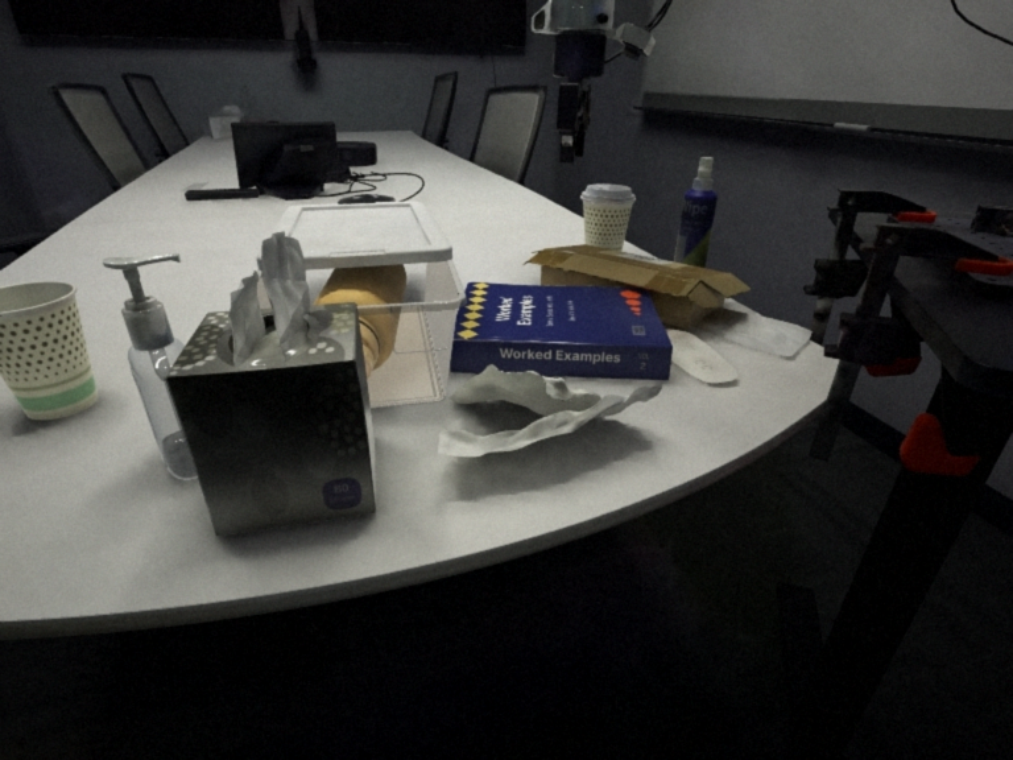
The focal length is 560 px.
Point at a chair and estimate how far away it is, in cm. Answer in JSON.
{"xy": [89, 108], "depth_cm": 184.3}
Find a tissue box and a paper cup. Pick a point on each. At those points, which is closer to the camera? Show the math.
Tissue box: pixel (290, 432), depth ≈ 37.8 cm
Paper cup: pixel (30, 314), depth ≈ 48.7 cm
Compare the depths: 37.8 < 48.7
Closer to the camera: tissue box
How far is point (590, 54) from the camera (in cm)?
77.9
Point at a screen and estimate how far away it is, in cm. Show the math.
Pixel: (289, 156)
Opposite edges: (236, 162), (338, 160)
Apparent span = √((338 − 236)² + (162 − 160)²) = 102 px
Real span ≈ 26.4 cm
Depth = focal length × real span ÷ apparent span = 560 × 26.4 ÷ 102 = 144.9 cm
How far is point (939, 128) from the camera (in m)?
1.438
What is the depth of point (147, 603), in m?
0.351
